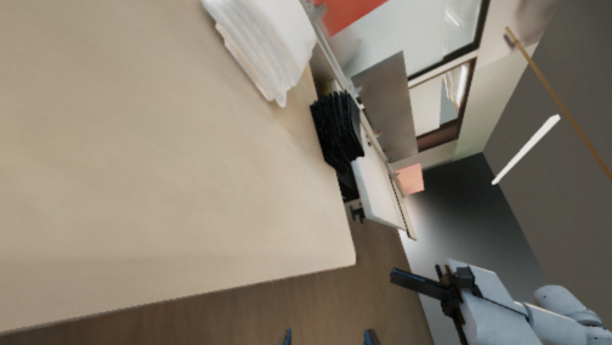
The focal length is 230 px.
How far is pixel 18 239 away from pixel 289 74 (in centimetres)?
37.7

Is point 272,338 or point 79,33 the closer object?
point 79,33

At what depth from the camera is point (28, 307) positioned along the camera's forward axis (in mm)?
116

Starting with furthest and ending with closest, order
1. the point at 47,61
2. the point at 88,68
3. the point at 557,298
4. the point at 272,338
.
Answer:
the point at 272,338 > the point at 557,298 > the point at 88,68 > the point at 47,61

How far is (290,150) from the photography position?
0.456 meters

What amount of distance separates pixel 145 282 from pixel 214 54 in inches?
11.96

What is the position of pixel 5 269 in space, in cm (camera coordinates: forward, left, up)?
(11.6, 14.3, -4.7)

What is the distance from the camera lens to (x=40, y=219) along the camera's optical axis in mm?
133

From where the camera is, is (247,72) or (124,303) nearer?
(124,303)

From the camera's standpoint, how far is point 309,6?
0.976m

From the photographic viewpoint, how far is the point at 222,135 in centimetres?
29.3

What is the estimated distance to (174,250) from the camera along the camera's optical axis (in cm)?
18.6

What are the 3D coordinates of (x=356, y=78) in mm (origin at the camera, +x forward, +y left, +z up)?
(1353, -298, 540)

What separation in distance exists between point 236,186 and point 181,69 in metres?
0.142

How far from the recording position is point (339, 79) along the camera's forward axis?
4.210 ft

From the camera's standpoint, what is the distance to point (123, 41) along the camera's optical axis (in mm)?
223

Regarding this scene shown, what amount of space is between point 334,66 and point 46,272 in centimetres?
126.5
